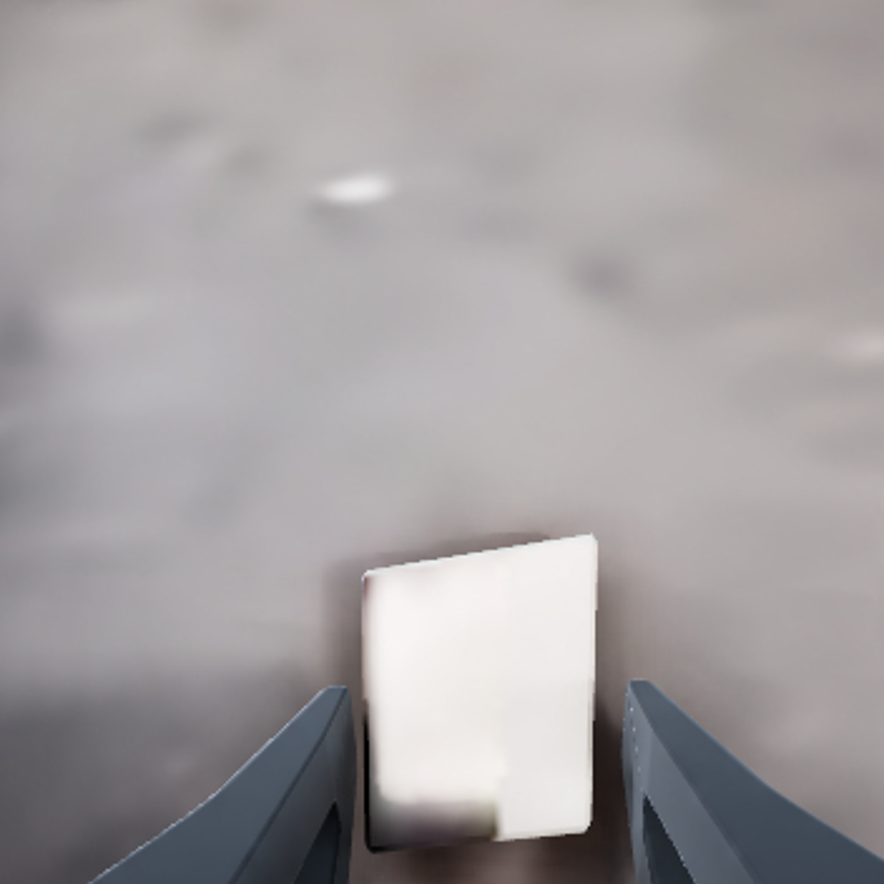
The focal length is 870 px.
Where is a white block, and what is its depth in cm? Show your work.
Position in the image: (443, 767)
Edge pixels: (479, 552), (479, 841)
Span in pixels = 841 - 552 = 289 px
Physical span ≈ 3.7 cm
Depth = focal length · physical span / span in pixels = 870 · 3.7 / 289 = 11.1 cm
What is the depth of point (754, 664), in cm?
12.6
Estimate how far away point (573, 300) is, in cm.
14.8
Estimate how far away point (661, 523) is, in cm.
13.4
